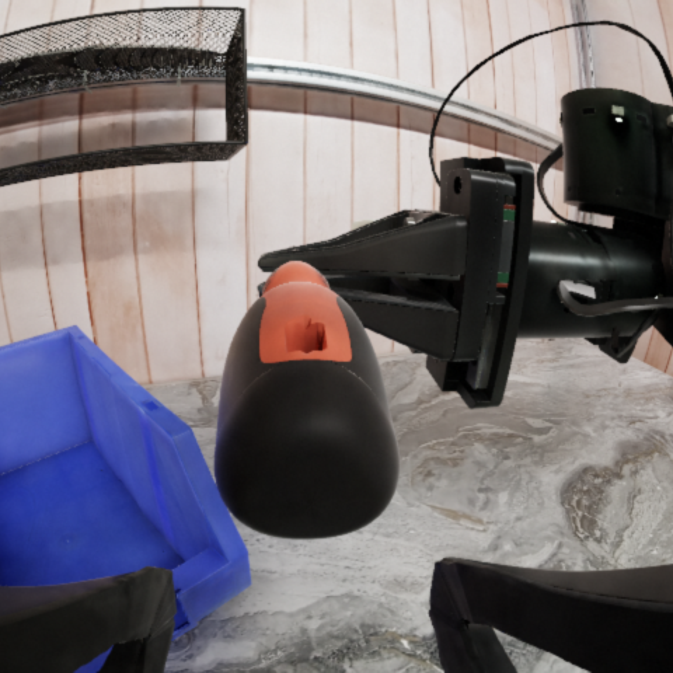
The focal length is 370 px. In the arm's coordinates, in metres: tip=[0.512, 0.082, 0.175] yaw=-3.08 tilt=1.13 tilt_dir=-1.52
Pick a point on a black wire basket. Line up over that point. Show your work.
Black wire basket: at (234, 66)
Spot straight below the gripper: below the picture
Offset right in the picture ≈ -0.060 m
Offset up in the picture ≈ 0.319 m
Picture right, in the arm's axes = (cos(yaw), sin(yaw)) = (cos(-3.08), sin(-3.08)) = (-0.998, -0.062)
Picture up, in the arm's axes = (-sin(yaw), cos(yaw)) = (0.062, -0.998)
Move = offset right × picture right + offset up × picture up = -0.060 × (-0.998, -0.062) + 0.319 × (0.062, -0.998) = (0.080, -0.315) m
Target = tip + move = (0.512, 0.082) + (0.080, -0.315) = (0.592, -0.233) m
Length of the move = √(0.080² + (-0.315)²) = 0.325 m
Lined up before moving (within 0.02 m)? 0.325 ≥ 0.02, so no
